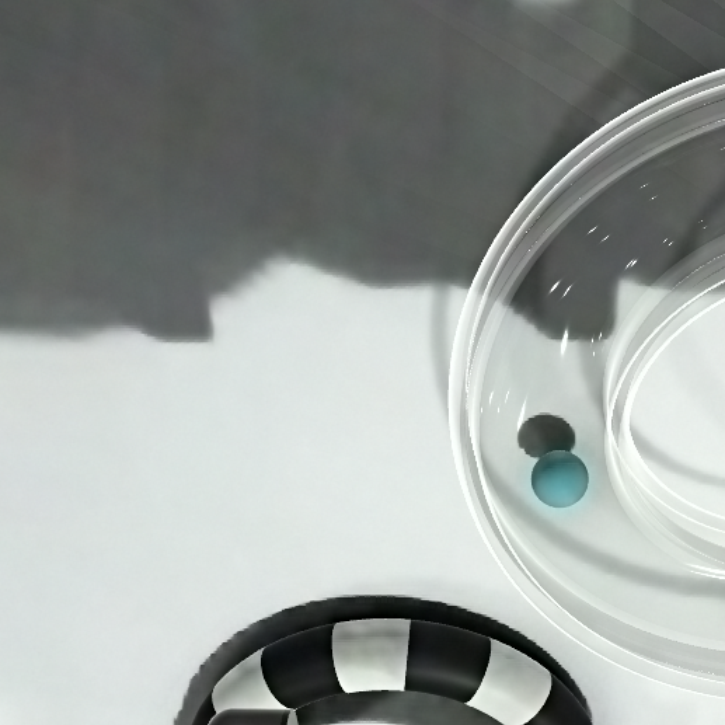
### Find the distance between the clear ring @ (x=715, y=143) and the camera.
(A) 14.8 cm
(B) 9.9 cm
A

### Which has the larger distance to the camera, the surface at (x=3, y=354) or the surface at (x=519, y=75)?
(A) the surface at (x=519, y=75)
(B) the surface at (x=3, y=354)
B

### Is the camera more than 33 cm away from the surface at (x=296, y=93)?
(A) No
(B) Yes
A

### Please report the distance between the lens and the surface at (x=138, y=480).
(A) 28.7 cm
(B) 20.3 cm
B

